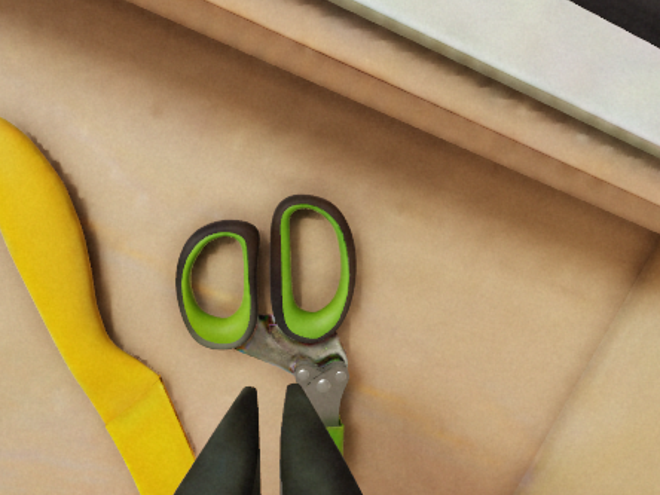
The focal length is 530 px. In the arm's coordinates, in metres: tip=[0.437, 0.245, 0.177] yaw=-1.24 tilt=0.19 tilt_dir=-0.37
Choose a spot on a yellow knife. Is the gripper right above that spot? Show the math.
Yellow knife: at (153, 416)
Going straight down, the gripper lands at: (243, 245)
Error right in the image ≈ -0.042 m
Error up in the image ≈ -0.082 m
Image right, in the arm's axes = (cos(yaw), sin(yaw)) = (cos(-1.24), sin(-1.24)) = (0.325, -0.946)
Image up, in the arm's axes = (-sin(yaw), cos(yaw)) = (0.946, 0.325)
Move = error right × image right + error up × image up = -0.042 × (0.325, -0.946) + (-0.082) × (0.946, 0.325) = (-0.091, 0.013) m
Goal = tip + move = (0.437, 0.245) + (-0.091, 0.013) = (0.346, 0.258) m
Length of the move = √((-0.091)² + 0.013²) = 0.092 m
Lined up (within 0.02 m)? 0.092 ≥ 0.02, so no
